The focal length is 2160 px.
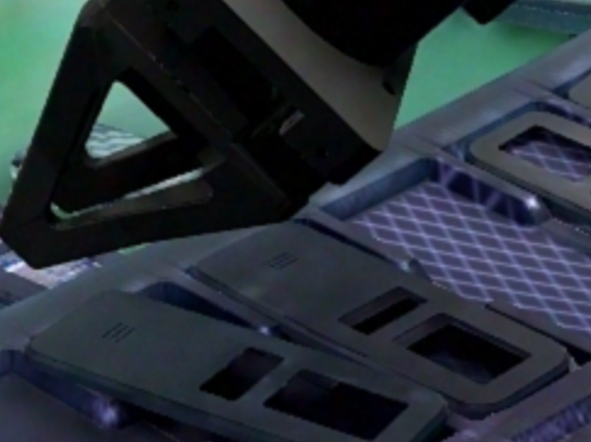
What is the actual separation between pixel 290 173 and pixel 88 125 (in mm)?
79

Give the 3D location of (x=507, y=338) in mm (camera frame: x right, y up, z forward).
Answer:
(60, -33, 617)

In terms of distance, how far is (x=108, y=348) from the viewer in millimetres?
600

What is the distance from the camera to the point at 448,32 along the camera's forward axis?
0.951 metres

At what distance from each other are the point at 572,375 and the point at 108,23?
19.9 centimetres

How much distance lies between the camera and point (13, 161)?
80.4 centimetres

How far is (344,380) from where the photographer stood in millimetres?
590

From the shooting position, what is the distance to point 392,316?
649mm

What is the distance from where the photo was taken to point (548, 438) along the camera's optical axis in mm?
587

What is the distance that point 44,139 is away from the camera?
19.84 inches

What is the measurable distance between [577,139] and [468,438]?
0.627 ft

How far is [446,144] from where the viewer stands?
726 mm

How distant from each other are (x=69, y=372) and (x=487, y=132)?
8.22 inches

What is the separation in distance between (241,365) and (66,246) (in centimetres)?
11.2

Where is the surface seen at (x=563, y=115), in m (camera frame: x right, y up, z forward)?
(0.092, 0.037, 0.751)

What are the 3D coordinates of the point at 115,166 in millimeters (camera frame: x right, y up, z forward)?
(-46, 14, 548)

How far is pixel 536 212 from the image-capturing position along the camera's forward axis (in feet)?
2.299
